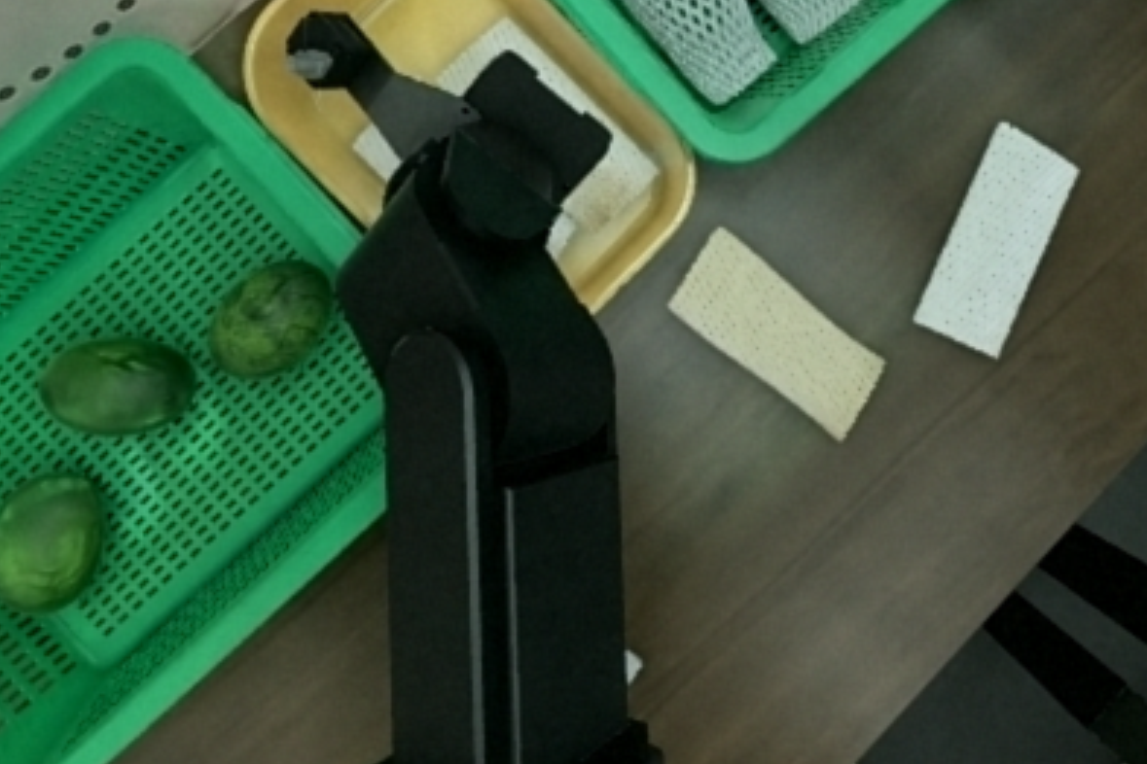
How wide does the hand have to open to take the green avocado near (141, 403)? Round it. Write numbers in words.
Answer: Two inches.
